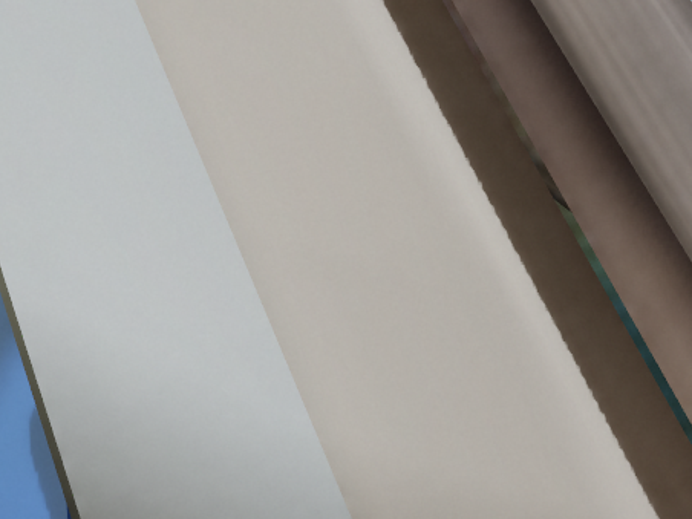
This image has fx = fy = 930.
Query: Could you tell me how far apart point (80, 35) and point (355, 355) really are?
Result: ~0.035 m.
Query: Could you tell me how far apart point (77, 137) and point (545, 409) really are?
Result: ~0.045 m.
Query: Could you tell me how far apart point (518, 9) and point (430, 187) really are?
Result: ~0.028 m.
Query: Estimate depth: point (77, 137).
Result: ~0.070 m.
